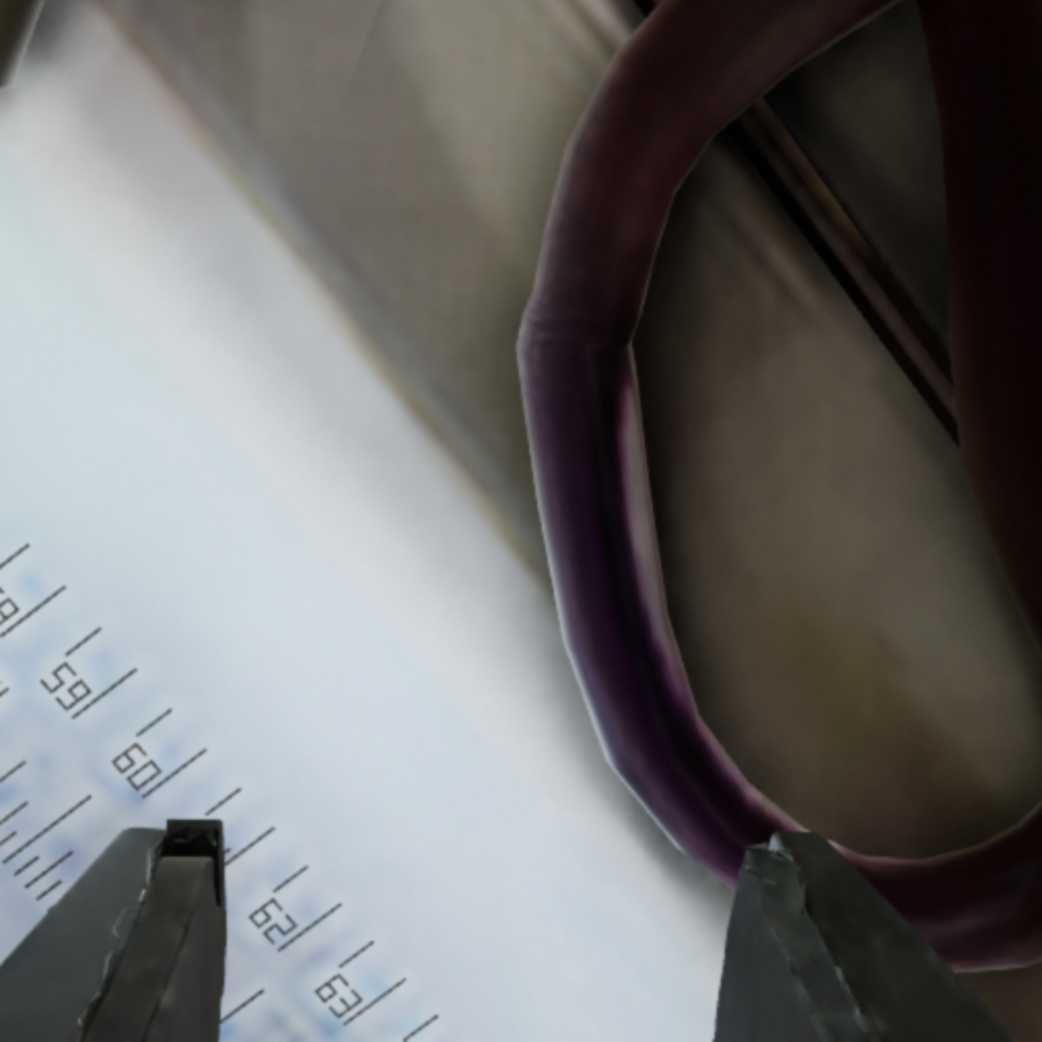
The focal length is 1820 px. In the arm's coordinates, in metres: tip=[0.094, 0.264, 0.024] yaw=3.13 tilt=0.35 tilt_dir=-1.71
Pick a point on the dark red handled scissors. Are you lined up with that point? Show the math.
Dark red handled scissors: at (1030, 225)
Spot straight below the gripper: (431, 557)
Error right in the picture ≈ 0.049 m
Error up in the picture ≈ 0.034 m
Picture right, in the arm's axes = (cos(yaw), sin(yaw)) = (cos(3.13), sin(3.13)) = (-1.000, 0.012)
Picture up, in the arm's axes = (-sin(yaw), cos(yaw)) = (-0.012, -1.000)
Move = error right × picture right + error up × picture up = 0.049 × (-1.000, 0.012) + 0.034 × (-0.012, -1.000) = (-0.049, -0.033) m
Goal = tip + move = (0.094, 0.264) + (-0.049, -0.033) = (0.045, 0.231) m
Distance to move = √((-0.049)² + (-0.033)²) = 0.059 m
Lined up (within 0.02 m)? 0.059 ≥ 0.02, so no
